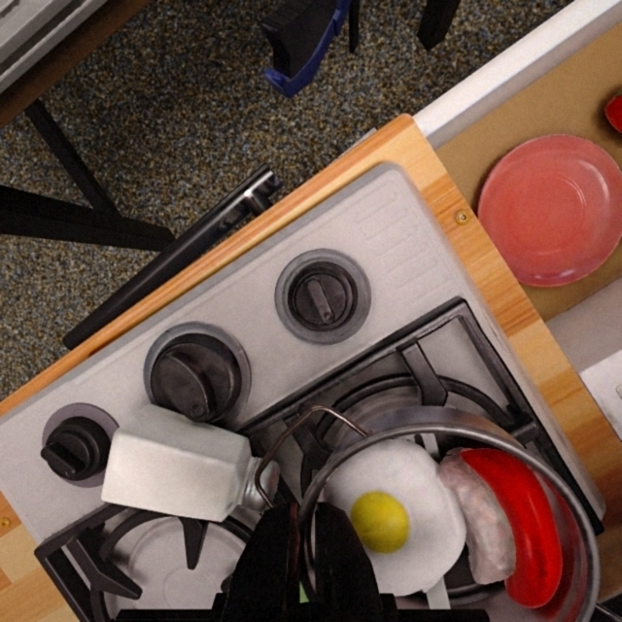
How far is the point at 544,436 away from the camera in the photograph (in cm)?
18.9

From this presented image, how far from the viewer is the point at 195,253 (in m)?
0.281

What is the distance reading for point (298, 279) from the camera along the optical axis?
192mm

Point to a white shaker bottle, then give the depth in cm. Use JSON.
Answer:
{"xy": [200, 479], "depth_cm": 17.5}

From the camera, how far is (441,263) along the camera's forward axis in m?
0.195

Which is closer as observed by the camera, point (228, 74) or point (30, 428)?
point (30, 428)

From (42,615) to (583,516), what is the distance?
319mm

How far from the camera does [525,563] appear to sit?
12.9cm

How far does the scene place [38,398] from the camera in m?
0.226

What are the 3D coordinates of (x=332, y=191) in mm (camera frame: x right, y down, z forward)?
(11, -63, 208)

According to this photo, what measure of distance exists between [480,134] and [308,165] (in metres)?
0.489

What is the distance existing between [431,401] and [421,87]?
67.9cm

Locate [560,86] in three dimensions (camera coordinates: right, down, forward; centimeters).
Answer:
(16.7, -15.1, 26.5)

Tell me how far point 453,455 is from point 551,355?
102 mm

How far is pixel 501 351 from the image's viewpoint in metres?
0.196

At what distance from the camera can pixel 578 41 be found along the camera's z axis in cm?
22.9

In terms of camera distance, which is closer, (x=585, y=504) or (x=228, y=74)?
(x=585, y=504)

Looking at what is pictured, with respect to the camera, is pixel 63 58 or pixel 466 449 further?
pixel 63 58

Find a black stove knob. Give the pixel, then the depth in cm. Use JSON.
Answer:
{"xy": [206, 362], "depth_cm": 20.1}
